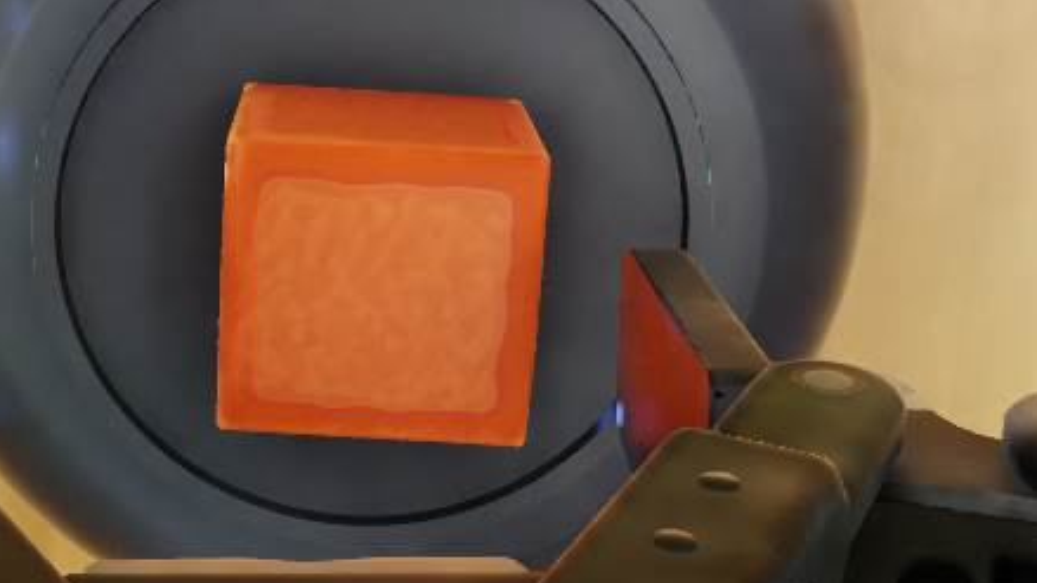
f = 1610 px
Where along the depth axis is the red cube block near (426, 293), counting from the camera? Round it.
19cm
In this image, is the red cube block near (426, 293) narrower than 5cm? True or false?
True
